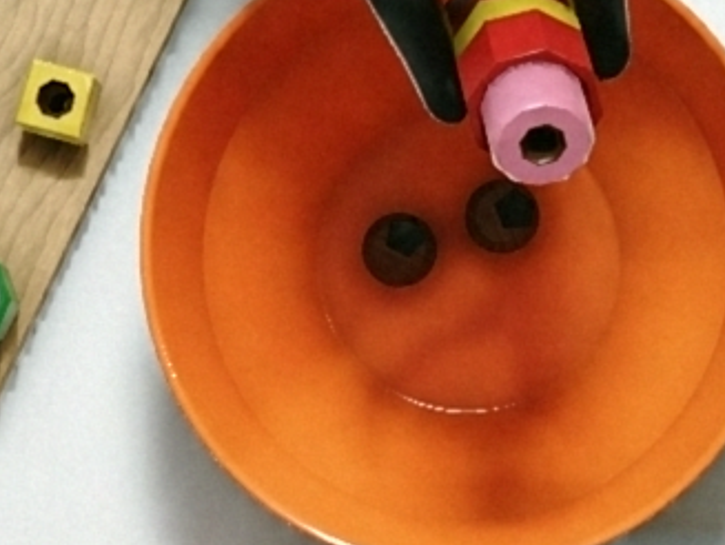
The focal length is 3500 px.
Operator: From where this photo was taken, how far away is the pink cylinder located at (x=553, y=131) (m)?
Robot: 0.743
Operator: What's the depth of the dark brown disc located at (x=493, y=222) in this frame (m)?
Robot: 0.879
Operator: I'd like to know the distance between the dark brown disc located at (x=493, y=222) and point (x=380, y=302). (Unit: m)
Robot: 0.036
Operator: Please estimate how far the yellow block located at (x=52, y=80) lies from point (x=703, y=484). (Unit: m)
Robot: 0.193
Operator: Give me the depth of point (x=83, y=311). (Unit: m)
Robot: 0.894
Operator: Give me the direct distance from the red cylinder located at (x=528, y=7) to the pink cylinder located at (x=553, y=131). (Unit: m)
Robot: 0.031
